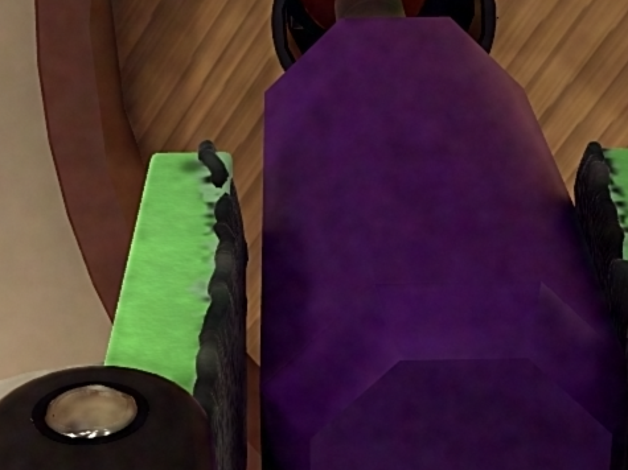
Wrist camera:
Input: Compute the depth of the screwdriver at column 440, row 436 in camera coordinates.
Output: 95 millimeters
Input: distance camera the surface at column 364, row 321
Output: 95 millimeters
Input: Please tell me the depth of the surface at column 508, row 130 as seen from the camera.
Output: 125 millimeters
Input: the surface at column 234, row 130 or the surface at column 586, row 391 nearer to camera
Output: The surface at column 586, row 391
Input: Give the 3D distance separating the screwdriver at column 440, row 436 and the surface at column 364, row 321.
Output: 8 millimeters
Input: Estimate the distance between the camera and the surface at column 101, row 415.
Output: 78 millimeters
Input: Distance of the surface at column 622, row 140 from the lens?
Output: 190 millimeters
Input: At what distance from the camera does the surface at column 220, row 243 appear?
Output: 105 millimeters
